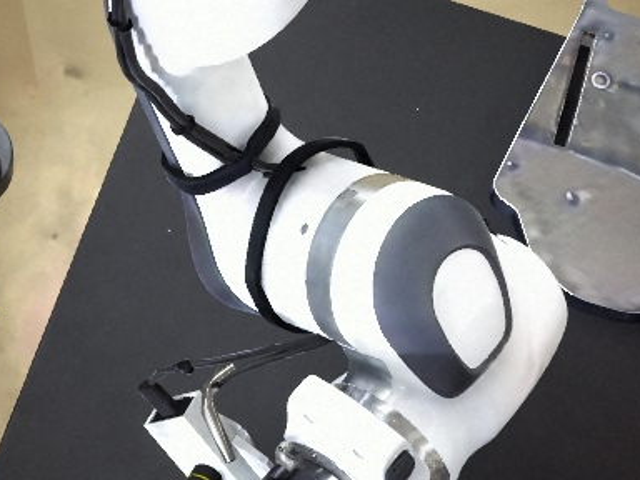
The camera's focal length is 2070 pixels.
From where this photo was taken, how far away is the spot at <45, 94>?
Answer: About 2.28 m
Any idea how far the spot at <627, 164> is from the spot at <269, 274>?
Answer: About 0.43 m
How far is the spot at <269, 274> from me, looking through this camera?
Answer: About 1.11 m
Looking at this photo, is the spot at <627, 164> farther from the camera than the spot at <87, 105>? (yes/no)
Answer: No
